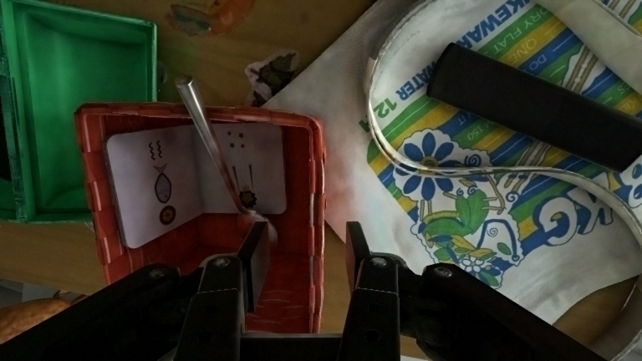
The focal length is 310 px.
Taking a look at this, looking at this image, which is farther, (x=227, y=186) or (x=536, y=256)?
(x=536, y=256)

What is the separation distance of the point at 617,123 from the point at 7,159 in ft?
1.40

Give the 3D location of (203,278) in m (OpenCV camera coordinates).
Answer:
(-0.034, 0.029, 0.091)

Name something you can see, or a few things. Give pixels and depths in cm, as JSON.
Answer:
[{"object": "silver spoon", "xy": [242, 221], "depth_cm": 24.2}]

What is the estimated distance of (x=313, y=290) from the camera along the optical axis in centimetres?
16.7

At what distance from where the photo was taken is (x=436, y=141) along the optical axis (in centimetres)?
23.5

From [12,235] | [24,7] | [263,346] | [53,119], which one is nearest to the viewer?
[263,346]

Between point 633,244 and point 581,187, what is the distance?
6.8 cm

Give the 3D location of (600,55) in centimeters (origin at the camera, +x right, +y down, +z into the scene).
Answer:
(18.9, -8.4, 21.2)

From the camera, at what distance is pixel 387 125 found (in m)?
0.23

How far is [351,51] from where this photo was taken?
218mm

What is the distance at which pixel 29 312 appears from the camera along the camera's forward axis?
2.329 ft

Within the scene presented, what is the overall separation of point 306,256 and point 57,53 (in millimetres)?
226

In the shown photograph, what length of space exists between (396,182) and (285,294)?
11.7 cm

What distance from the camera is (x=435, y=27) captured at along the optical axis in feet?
0.70

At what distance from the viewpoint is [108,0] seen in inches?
8.84

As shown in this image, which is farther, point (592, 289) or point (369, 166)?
point (592, 289)

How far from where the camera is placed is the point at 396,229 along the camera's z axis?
9.89 inches
